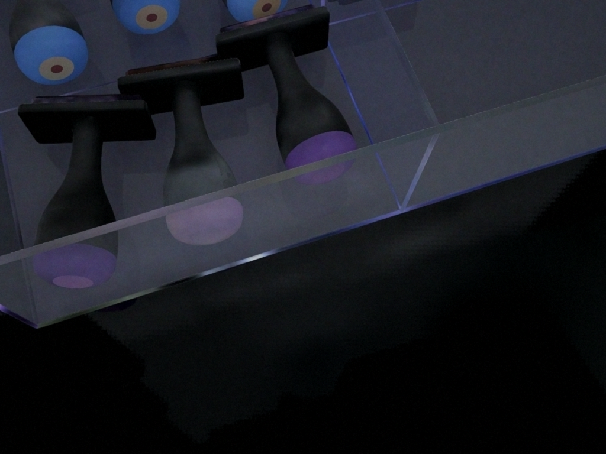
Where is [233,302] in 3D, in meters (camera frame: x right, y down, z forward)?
(-0.021, 0.023, 0.192)

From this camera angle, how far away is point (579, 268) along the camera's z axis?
198 mm

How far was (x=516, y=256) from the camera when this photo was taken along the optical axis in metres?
0.199

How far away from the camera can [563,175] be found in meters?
0.210

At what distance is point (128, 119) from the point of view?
0.196 meters

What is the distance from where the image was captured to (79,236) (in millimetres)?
139

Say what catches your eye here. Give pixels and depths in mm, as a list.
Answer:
- stamp [276,46]: 206 mm

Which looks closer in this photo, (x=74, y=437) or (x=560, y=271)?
(x=74, y=437)

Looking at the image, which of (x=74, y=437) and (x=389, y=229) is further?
(x=389, y=229)

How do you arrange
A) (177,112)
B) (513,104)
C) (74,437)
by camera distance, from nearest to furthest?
(513,104) → (74,437) → (177,112)

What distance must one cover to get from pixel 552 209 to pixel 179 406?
0.132 meters

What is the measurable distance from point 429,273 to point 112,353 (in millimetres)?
99

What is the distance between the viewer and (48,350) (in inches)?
7.30

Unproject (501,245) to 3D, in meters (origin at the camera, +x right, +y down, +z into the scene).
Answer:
(0.063, 0.006, 0.200)

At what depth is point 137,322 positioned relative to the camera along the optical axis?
0.620 ft

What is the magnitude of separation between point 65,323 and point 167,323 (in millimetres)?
30

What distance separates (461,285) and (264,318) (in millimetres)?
62

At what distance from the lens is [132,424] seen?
178 mm
